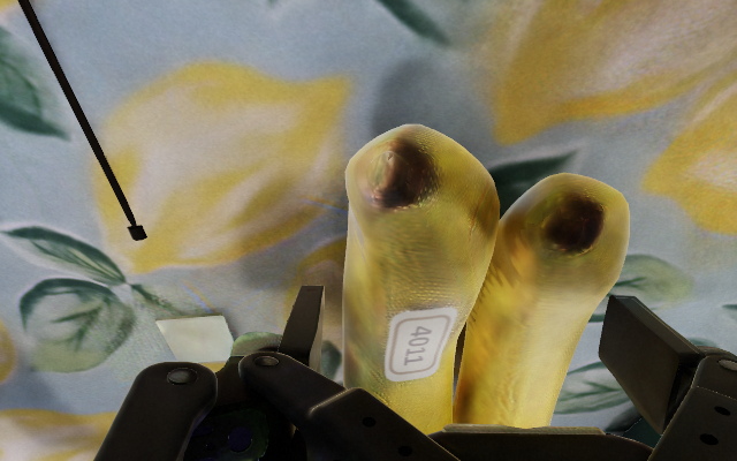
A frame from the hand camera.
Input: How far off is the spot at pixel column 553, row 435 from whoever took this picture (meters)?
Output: 0.095 meters
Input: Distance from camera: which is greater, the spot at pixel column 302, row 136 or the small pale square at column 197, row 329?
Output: the small pale square at column 197, row 329
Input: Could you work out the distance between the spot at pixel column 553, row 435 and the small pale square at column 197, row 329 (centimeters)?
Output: 12.8 centimeters
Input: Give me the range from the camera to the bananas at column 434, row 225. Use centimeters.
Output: 8.7 centimeters
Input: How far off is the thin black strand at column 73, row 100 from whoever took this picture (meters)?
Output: 0.132 meters
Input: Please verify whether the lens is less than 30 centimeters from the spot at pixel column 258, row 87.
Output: yes
